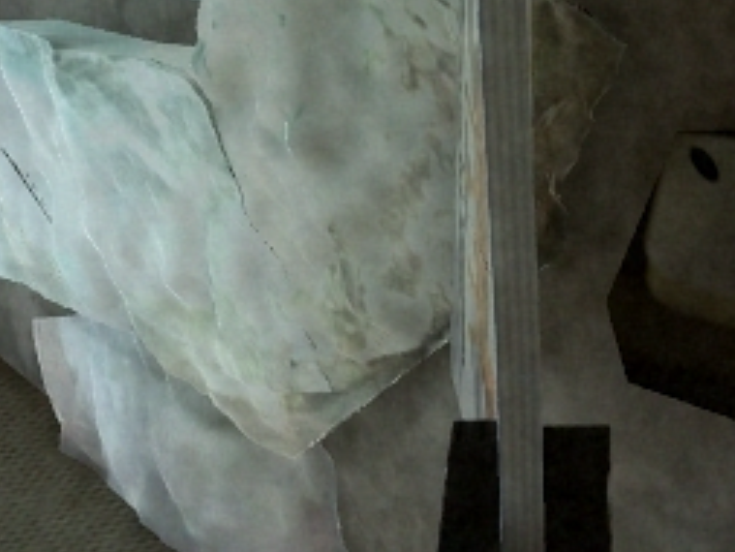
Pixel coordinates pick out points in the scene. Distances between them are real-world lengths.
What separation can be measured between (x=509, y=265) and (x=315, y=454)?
32.7 cm

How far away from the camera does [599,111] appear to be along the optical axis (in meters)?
0.35

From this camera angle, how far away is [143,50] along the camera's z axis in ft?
1.49

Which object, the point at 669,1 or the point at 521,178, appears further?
the point at 669,1

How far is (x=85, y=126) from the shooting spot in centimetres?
45.7

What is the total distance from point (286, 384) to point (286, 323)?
0.02 m

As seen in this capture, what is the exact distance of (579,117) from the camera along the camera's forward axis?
0.34 meters

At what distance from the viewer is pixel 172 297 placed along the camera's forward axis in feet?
1.54

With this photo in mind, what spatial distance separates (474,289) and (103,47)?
15.5 centimetres

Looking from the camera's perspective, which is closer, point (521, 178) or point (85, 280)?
point (521, 178)

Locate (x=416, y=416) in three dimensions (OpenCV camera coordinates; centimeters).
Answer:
(1.1, 3.2, 43.0)

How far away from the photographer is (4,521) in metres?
0.54

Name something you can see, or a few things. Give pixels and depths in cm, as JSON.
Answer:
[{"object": "crumpled whitish wrapping", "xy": [321, 190], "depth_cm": 39.4}]

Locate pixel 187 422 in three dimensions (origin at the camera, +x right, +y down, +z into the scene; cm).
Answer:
(-4.7, 3.9, 50.1)

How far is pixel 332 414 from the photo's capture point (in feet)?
1.42

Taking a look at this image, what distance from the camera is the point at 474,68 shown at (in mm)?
321

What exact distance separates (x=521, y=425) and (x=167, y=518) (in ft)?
1.25
